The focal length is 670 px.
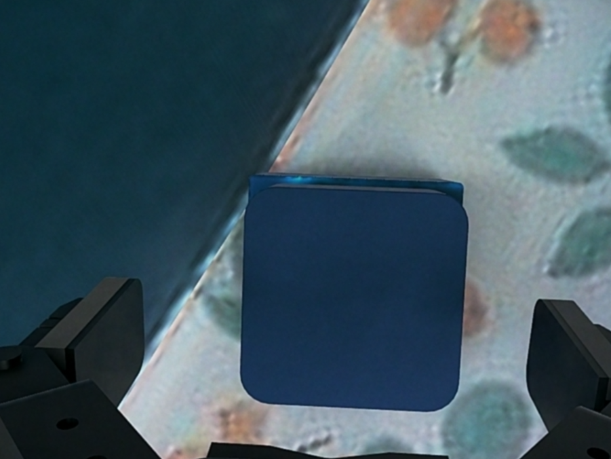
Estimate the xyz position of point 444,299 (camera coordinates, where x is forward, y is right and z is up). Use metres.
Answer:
(0.173, 0.036, -0.018)

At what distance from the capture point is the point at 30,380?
99mm

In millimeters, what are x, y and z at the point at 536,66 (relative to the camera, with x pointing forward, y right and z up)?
(225, 78, 55)

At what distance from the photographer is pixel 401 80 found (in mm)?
228

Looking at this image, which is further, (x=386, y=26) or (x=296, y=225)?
(x=386, y=26)

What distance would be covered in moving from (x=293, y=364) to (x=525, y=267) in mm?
100

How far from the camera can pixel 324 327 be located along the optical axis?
175 mm

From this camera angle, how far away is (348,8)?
22.7 cm

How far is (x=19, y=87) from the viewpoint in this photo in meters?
0.24

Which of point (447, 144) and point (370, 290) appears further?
point (447, 144)

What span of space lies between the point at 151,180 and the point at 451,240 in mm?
115

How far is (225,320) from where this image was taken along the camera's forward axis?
0.787ft

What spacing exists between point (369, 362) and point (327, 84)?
101 millimetres

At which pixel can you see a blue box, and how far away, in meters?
(366, 295), 0.174 meters

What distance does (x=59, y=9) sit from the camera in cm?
23.3

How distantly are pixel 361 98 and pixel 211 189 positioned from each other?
61 mm

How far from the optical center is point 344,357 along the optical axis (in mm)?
176
